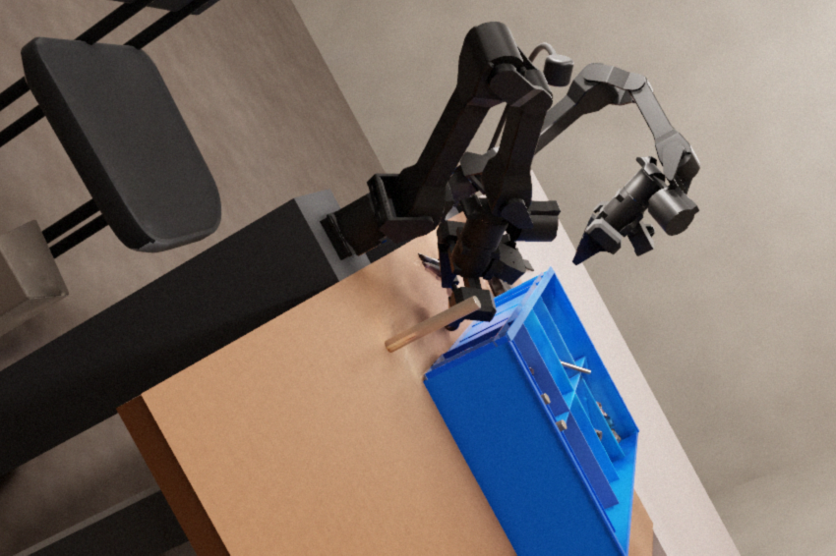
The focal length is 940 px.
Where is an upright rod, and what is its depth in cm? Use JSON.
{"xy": [406, 335], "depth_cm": 125.9}
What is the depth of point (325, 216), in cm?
130.8
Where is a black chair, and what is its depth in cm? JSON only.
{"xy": [169, 210], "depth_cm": 156.6}
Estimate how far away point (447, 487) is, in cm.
123.4
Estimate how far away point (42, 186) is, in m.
2.026
